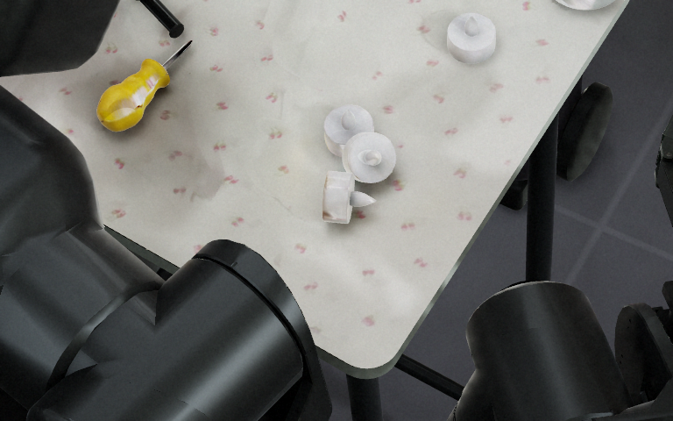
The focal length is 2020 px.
The tipped white tea light @ (340,181) — depth, in centimeters? Leave out the unit.
144
Pixel (347,355) — depth, in centimeters? Leave out the unit.
141
What is the direct line distance between the yellow screwdriver @ (119,110) and the tipped white tea light @ (340,181), in centimeters? Leave out the unit.
18
Now determine: the yellow screwdriver @ (119,110) or pixel (655,339), which is farther from the camera?
yellow screwdriver @ (119,110)
I want to know how far pixel (13,390) is from pixel (347,355). (Unit: centimeters) Leave out the unit.
40
For this image, determine the depth of pixel (13,390). (Unit: centimeters) Leave out the unit.
105
Between pixel (29,186) and pixel (459,224), which is further from where the shot was taken?
pixel (459,224)
Which sits closer to the camera, pixel (436,32) or pixel (226,318), in this frame?
pixel (226,318)
